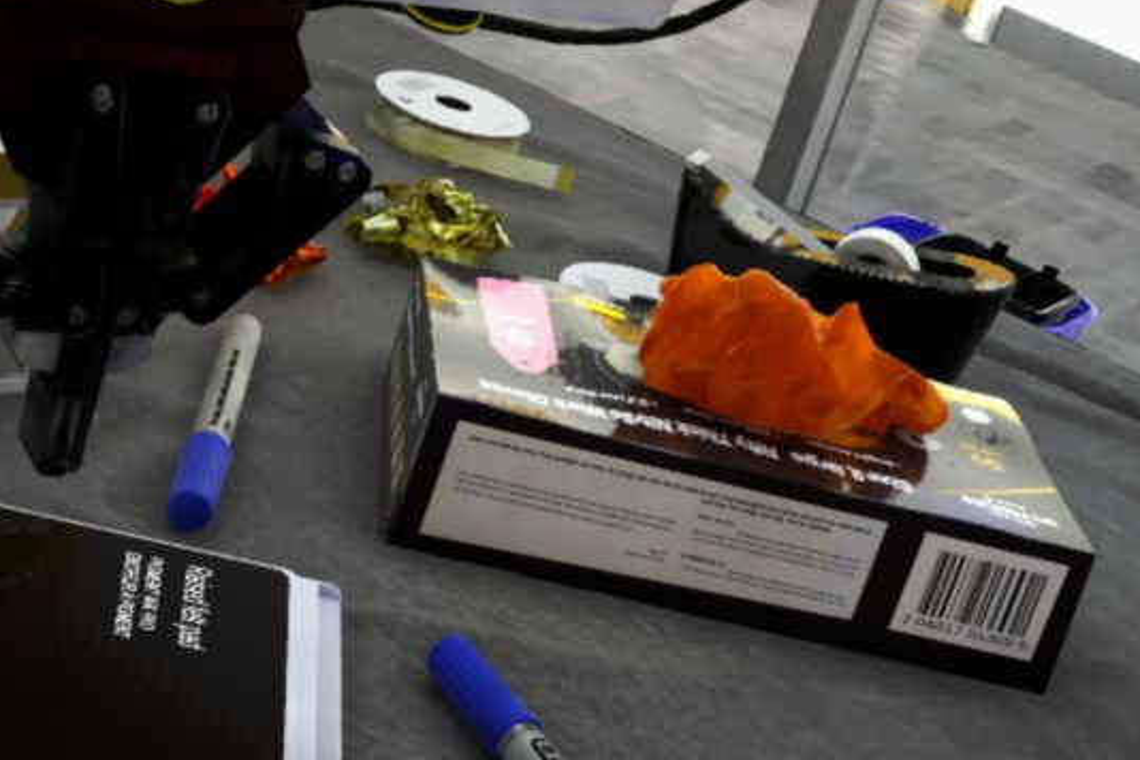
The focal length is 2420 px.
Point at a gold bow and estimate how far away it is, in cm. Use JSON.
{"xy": [472, 229], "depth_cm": 106.1}
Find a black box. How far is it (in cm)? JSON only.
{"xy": [746, 526], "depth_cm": 82.8}
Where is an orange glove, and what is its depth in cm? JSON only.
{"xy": [765, 361], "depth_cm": 81.8}
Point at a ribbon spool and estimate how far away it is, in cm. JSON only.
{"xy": [481, 139], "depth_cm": 120.9}
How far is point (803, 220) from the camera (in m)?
1.31
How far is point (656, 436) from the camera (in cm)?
82.2
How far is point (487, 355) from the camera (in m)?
0.84
